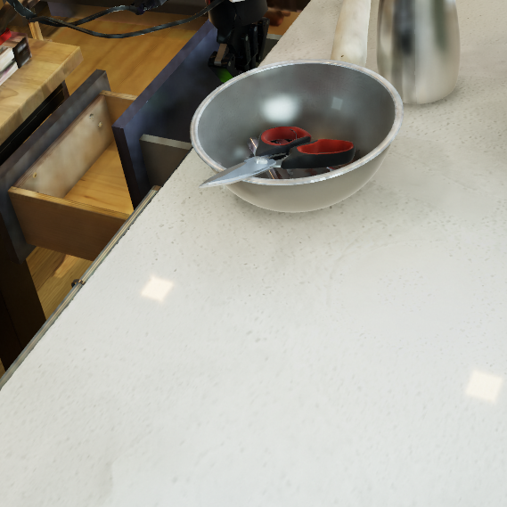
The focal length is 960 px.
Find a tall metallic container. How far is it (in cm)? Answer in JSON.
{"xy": [409, 53], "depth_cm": 96.6}
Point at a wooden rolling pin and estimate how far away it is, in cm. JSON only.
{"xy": [354, 46], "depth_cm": 104.4}
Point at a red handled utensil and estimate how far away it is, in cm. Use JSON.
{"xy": [304, 148], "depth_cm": 91.5}
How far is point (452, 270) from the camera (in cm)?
82.0
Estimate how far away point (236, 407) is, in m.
0.750
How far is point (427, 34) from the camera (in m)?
0.951
